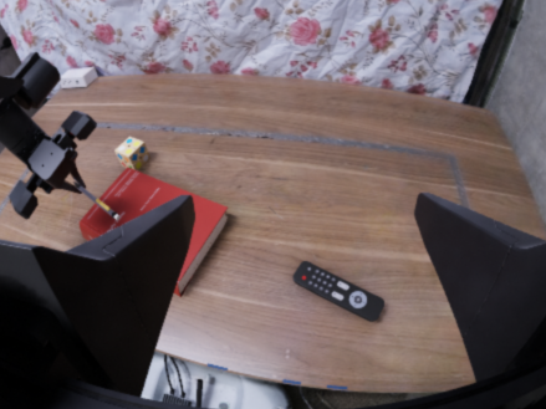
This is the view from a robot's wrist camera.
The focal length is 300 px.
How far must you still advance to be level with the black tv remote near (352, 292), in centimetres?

It's 20cm.

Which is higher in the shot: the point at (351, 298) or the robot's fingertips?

In the shot, the robot's fingertips appear higher than the point at (351, 298).

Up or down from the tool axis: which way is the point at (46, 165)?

Shift down.

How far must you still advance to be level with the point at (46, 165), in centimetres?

It's 19cm.

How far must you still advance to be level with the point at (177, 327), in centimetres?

It's 16cm.

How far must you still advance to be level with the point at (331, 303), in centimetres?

It's 20cm.

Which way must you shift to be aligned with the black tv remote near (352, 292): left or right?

Looks like right.

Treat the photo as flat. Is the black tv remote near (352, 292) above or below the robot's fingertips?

The black tv remote near (352, 292) appears below the robot's fingertips in the photo.

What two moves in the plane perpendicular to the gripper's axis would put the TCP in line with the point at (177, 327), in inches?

Move 6in to the left and 12in down.

